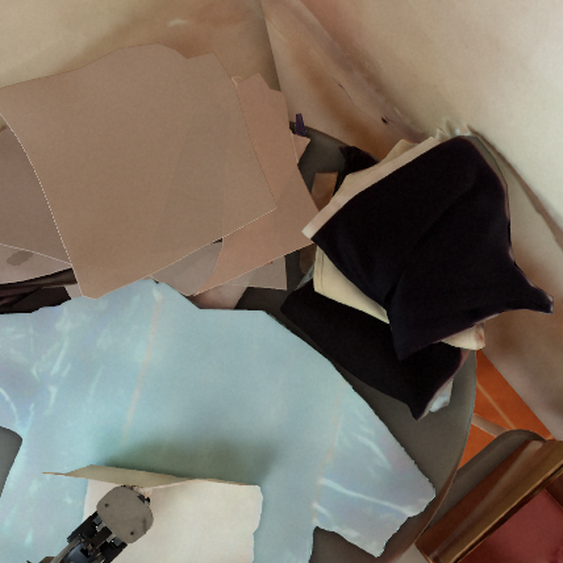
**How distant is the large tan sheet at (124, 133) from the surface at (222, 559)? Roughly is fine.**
58 centimeters.

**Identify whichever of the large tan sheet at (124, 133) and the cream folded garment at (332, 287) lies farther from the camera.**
The large tan sheet.

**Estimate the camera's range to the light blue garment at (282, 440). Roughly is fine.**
91 centimeters.

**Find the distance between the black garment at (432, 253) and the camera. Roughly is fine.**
78 centimeters.

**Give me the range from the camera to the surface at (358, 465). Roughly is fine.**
90 centimeters.

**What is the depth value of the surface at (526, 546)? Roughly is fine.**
104 centimeters.

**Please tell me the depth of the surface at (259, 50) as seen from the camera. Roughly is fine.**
138 centimeters.

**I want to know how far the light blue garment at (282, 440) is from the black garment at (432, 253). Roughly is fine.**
32 centimeters.

